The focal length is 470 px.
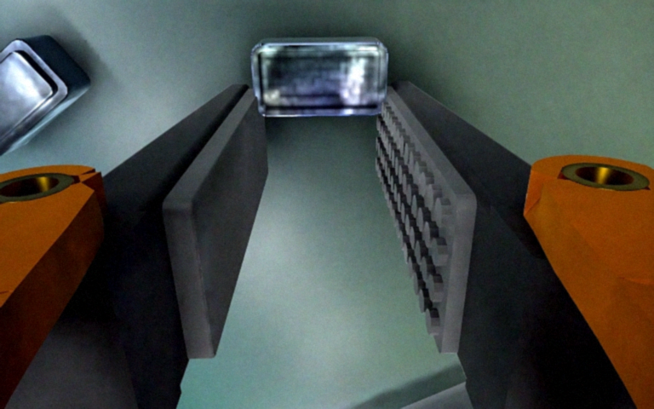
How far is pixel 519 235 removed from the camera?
0.121 feet

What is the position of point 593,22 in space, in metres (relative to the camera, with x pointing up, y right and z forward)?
(0.042, 0.061, 0.107)

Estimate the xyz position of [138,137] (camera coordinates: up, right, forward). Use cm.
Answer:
(1.7, -4.7, 11.6)

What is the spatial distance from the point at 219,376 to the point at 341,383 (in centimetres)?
3.9

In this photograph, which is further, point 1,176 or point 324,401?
point 324,401

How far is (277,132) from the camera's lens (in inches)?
4.57

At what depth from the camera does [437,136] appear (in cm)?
6.4

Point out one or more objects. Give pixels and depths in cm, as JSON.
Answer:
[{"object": "glossy dark block", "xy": [304, 89], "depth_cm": 9.5}]

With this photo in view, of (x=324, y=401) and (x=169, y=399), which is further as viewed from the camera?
(x=324, y=401)

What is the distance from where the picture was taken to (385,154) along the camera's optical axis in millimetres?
94

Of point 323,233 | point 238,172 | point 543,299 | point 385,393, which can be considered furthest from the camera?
point 385,393

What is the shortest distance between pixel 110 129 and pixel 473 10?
91mm

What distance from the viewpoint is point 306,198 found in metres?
0.12

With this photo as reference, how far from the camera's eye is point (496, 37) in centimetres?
10.8

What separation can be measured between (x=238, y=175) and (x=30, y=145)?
0.247 feet

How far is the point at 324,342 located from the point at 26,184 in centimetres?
11.7

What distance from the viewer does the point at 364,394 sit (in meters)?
0.15

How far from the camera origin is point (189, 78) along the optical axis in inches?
4.34
